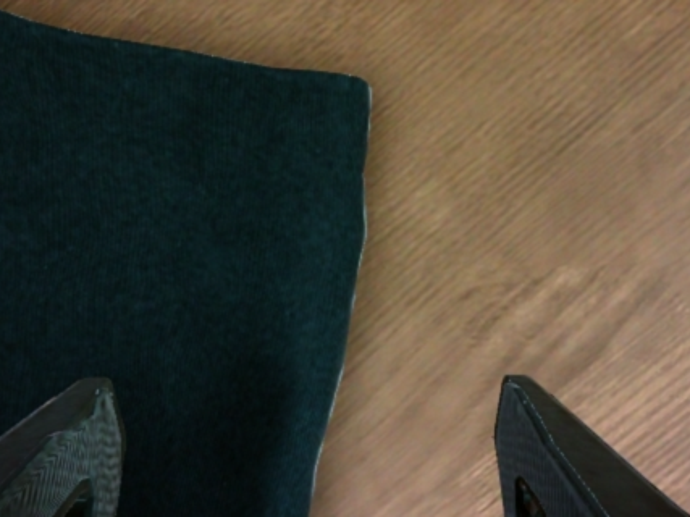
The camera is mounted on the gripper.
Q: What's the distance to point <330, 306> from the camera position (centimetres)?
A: 14.9 centimetres.
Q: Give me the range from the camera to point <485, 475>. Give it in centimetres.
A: 15.4 centimetres.
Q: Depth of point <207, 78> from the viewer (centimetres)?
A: 16.0 centimetres.
